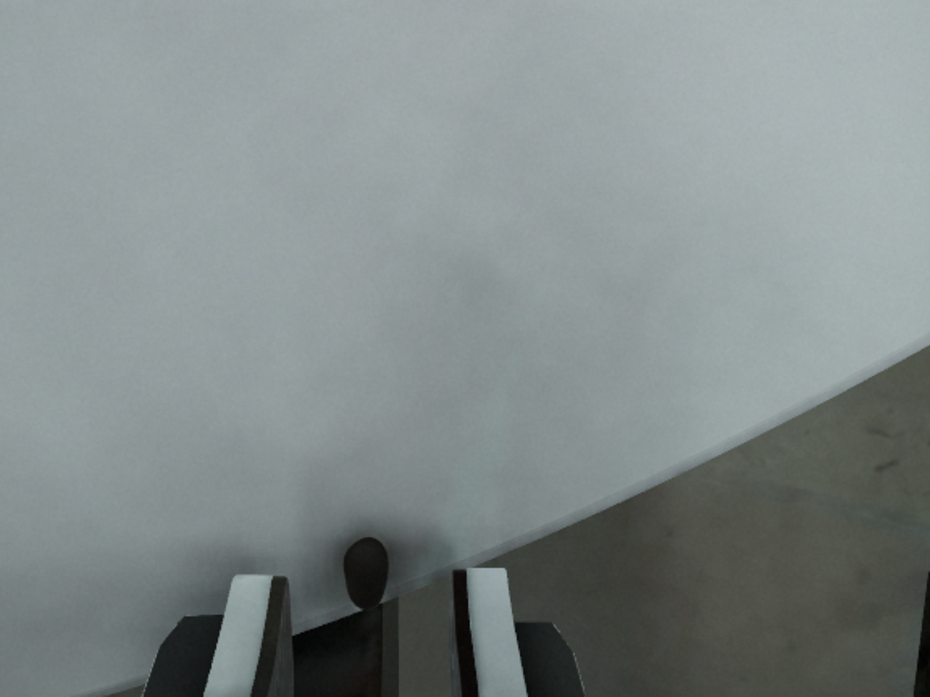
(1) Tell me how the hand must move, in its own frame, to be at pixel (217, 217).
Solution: Move the gripper 17 mm left, 50 mm up and 8 mm forward.
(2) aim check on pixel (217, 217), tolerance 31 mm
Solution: No.
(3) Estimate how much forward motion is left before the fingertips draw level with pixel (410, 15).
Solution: Around 8 mm forward.
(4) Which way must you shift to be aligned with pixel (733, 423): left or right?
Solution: Hmm, right.
